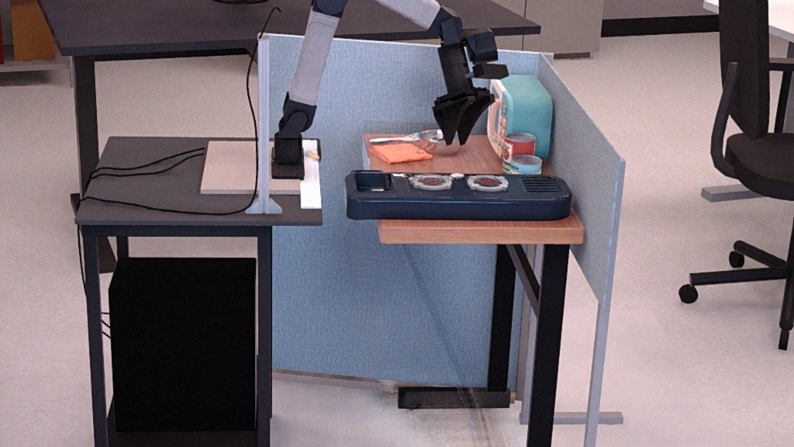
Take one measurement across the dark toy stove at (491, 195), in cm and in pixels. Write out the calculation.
Physical size ~ 44.9 cm
Edge pixels: (344, 195), (572, 196)
Apparent size = sqrt((572 - 344)**2 + (196 - 195)**2) = 228 px
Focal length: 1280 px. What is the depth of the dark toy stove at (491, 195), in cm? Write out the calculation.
Distance from the camera = focal length * physical size / apparent size = 1280 * 44.9 / 228 = 252.1 cm
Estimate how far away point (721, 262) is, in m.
4.222
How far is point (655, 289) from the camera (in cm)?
399.7
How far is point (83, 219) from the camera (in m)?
2.447
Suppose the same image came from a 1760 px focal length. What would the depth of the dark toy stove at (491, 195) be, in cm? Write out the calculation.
Distance from the camera = focal length * physical size / apparent size = 1760 * 44.9 / 228 = 346.6 cm
